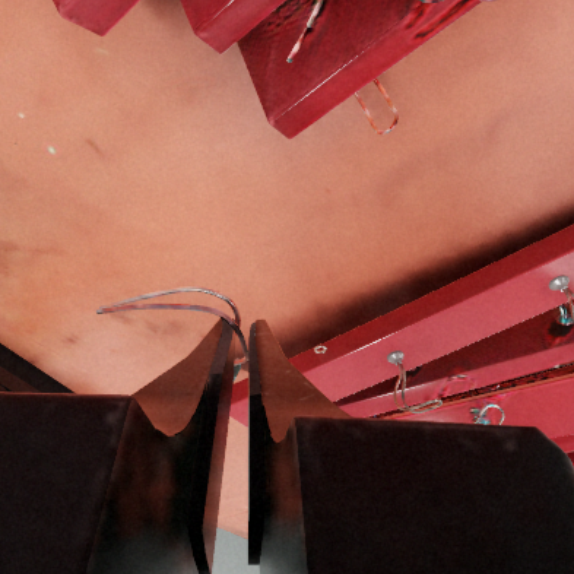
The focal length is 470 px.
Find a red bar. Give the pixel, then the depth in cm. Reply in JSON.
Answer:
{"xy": [520, 281], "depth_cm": 24.9}

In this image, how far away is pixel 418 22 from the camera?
0.14 meters

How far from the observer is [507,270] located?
0.25 meters

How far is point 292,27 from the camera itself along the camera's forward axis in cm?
15.1

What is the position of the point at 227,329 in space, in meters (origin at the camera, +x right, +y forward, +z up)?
(-0.017, 0.129, -0.011)

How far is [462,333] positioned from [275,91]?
0.18m

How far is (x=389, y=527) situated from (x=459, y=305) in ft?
0.79

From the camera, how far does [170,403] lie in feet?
0.27

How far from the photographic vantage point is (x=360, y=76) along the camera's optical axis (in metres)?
0.15

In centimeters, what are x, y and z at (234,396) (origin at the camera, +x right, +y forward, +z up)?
(-3.3, 29.4, -6.7)

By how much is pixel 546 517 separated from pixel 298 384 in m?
0.06

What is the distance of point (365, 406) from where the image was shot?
313mm

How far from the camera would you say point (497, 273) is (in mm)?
252

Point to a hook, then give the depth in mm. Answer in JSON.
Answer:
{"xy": [235, 327], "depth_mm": 132}

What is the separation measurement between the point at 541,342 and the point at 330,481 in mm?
297

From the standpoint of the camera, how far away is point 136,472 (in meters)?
0.04

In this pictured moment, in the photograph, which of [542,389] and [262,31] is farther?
[542,389]

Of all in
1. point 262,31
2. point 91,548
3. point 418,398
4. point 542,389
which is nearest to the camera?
point 91,548

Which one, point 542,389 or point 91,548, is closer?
point 91,548
